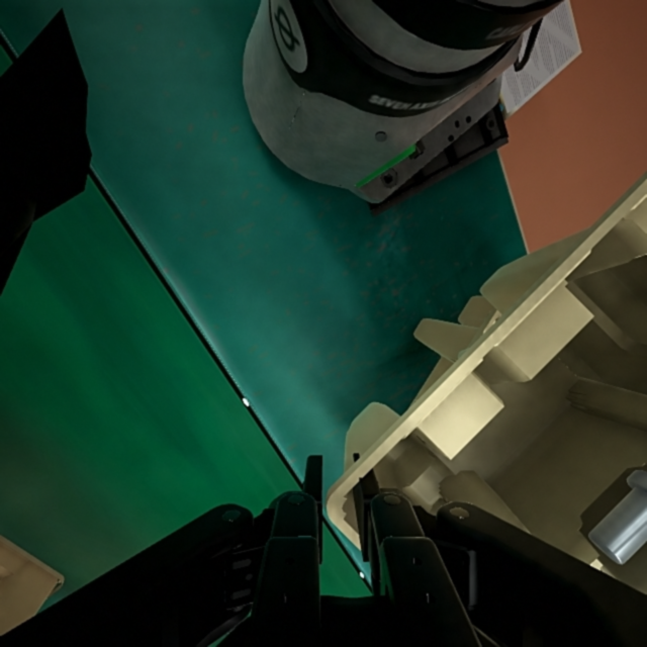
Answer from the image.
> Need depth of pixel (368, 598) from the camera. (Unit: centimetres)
~6.7 centimetres
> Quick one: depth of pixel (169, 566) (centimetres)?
~7.2 centimetres
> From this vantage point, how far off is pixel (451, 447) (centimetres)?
~13.2 centimetres
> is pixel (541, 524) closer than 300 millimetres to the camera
yes
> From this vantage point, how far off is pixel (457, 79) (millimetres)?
~141 millimetres
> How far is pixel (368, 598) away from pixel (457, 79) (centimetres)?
~18.8 centimetres
